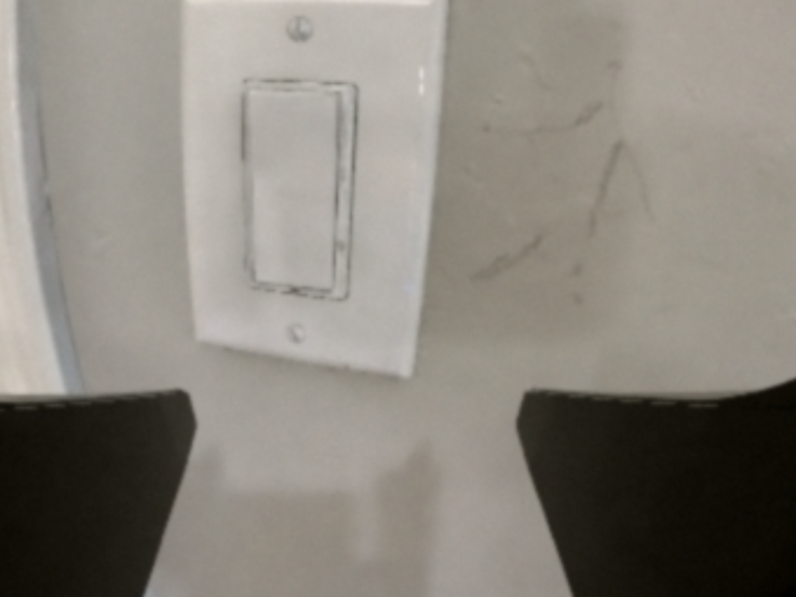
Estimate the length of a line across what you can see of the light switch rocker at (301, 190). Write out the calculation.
Physical span ≈ 2.6 cm
Opposite edges: (254, 190), (338, 190)
Apparent span = 338 − 254 = 84 px
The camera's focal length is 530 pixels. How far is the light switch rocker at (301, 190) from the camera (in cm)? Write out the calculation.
Distance from the camera = focal length × physical span ÷ apparent span = 530 × 2.6 ÷ 84 = 16.4 cm
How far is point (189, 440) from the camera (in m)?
0.108
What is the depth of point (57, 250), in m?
0.197
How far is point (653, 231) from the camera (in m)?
0.145
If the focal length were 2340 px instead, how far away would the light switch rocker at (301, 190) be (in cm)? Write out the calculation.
Distance from the camera = focal length × physical span ÷ apparent span = 2340 × 2.6 ÷ 84 = 72.4 cm
